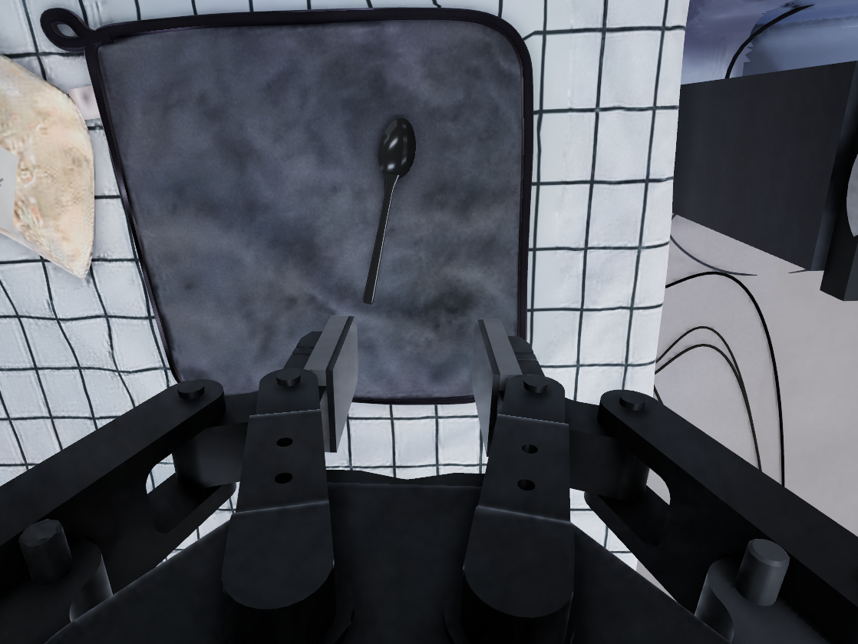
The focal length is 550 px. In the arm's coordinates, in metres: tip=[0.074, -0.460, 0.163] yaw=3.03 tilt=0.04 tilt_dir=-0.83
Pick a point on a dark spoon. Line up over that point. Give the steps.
Dark spoon: pixel (398, 140)
Spot straight below the gripper: (433, 211)
Error right in the image: about -0.025 m
Error up in the image: about 0.047 m
Image right, in the arm's axes = (cos(yaw), sin(yaw)) = (cos(3.03), sin(3.03)) = (-0.994, 0.111)
Image up, in the arm's axes = (-sin(yaw), cos(yaw)) = (-0.111, -0.994)
Move = error right * image right + error up * image up = -0.025 * (-0.994, 0.111) + 0.047 * (-0.111, -0.994) = (0.020, -0.049) m
Goal = tip + move = (0.074, -0.460) + (0.020, -0.049) = (0.094, -0.509) m
Length of the move = sqrt(0.020^2 + (-0.049)^2) = 0.053 m
Already lined up (within 0.02 m)? 0.053 >= 0.02, so no
